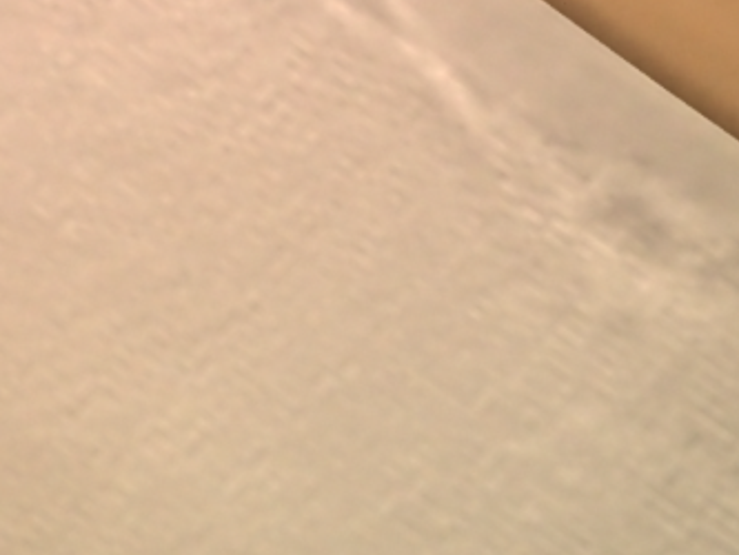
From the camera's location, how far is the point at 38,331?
70.3cm

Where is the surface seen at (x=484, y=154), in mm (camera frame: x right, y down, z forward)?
(13, -14, 716)

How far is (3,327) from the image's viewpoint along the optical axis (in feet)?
2.307

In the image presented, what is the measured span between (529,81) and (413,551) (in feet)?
0.194

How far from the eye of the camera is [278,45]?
71.9 centimetres

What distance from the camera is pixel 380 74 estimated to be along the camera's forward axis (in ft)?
2.359

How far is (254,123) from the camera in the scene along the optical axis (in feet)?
2.347

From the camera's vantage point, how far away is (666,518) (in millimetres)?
698

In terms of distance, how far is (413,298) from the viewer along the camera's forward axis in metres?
0.708

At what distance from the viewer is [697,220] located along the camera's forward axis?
714mm

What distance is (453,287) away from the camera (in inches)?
27.92

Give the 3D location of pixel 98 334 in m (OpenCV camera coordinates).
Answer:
(-0.030, 0.006, 0.704)

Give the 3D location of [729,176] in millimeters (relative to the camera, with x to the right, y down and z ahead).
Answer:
(40, -11, 717)
